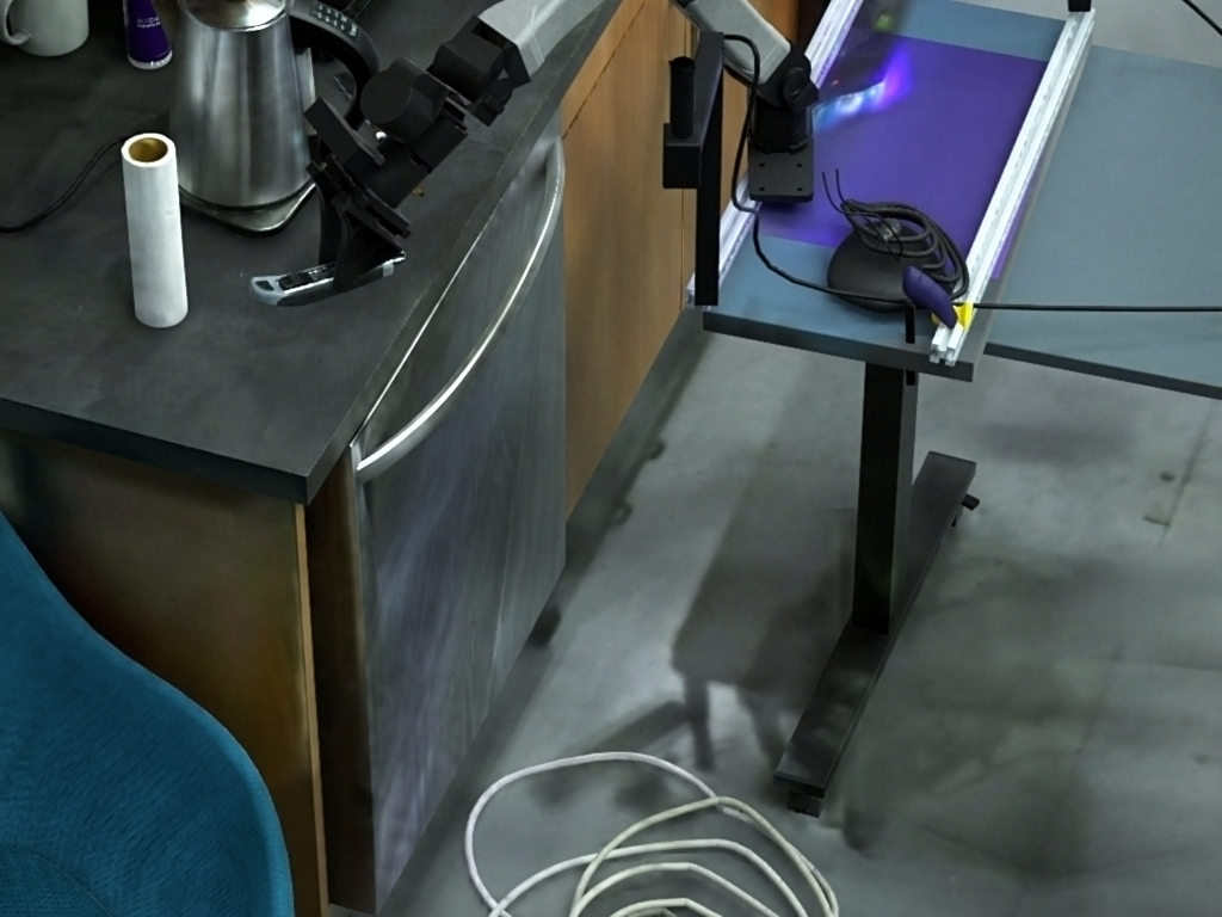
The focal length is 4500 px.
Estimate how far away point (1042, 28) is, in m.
5.033
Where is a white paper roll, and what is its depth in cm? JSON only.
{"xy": [159, 241], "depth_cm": 446.6}
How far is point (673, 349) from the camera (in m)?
5.818
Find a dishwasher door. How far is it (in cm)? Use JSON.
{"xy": [475, 417], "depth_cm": 483.8}
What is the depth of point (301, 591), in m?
4.519
